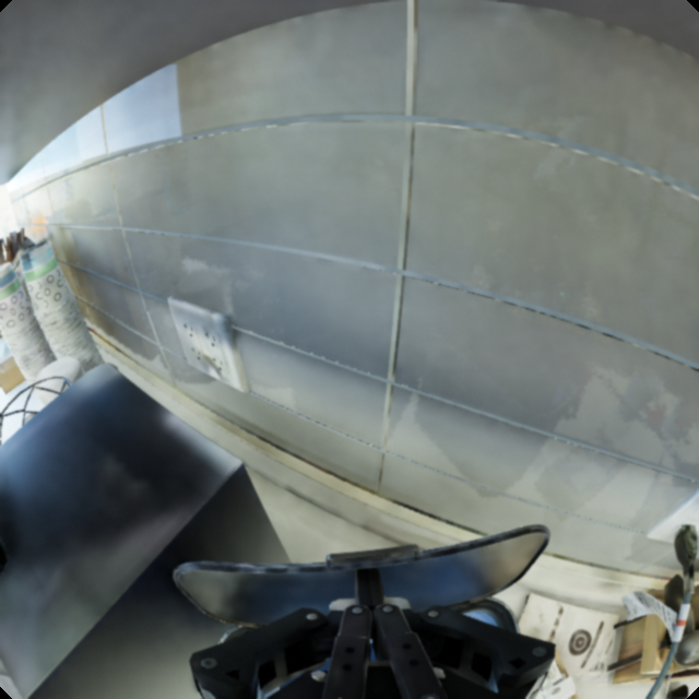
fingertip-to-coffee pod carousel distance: 16 in.
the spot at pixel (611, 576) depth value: 11 in.
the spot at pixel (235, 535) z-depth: 8 in.
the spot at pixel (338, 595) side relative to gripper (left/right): Left.
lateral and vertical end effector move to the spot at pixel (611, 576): Right 13 in; down 6 in.
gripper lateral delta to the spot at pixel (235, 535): Left 4 in.
